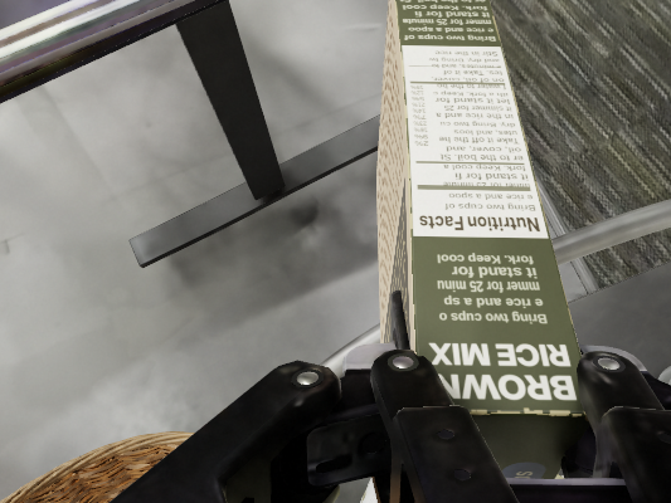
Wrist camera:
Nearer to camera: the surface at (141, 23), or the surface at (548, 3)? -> surface at (141, 23)
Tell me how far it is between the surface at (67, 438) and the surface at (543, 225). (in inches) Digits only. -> 51.9
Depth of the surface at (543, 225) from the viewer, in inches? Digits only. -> 5.8
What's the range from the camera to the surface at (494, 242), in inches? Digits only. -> 5.7
